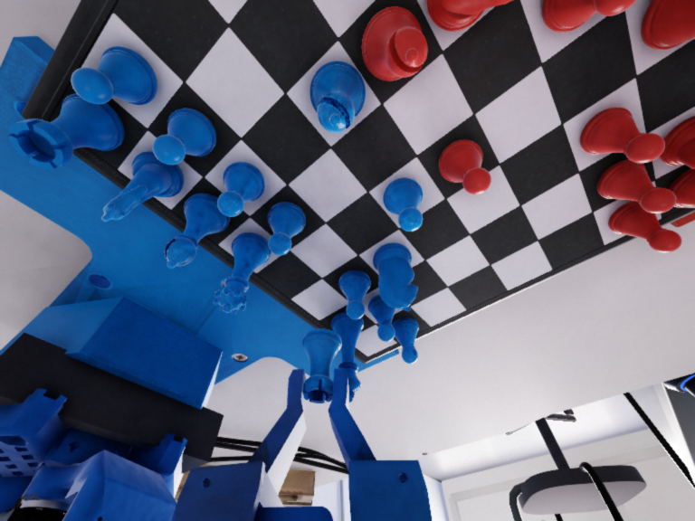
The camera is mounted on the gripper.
required lateral move for the red bishop near x=386, y=33	right
distance, fingertips to the blue bishop near x=332, y=89 (cm)	9.9
end effector advance needed to reach the red bishop near x=386, y=33 (cm)	3.1
